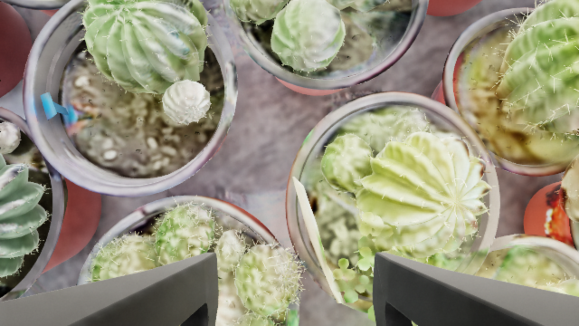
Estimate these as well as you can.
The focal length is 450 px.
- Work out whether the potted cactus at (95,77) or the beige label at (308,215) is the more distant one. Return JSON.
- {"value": "potted cactus"}
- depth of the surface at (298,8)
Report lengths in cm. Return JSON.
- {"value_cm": 22.4}
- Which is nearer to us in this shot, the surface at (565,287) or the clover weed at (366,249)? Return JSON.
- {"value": "clover weed at (366,249)"}
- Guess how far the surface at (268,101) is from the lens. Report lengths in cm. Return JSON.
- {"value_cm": 33.7}
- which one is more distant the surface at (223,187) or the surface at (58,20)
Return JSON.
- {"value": "surface at (223,187)"}
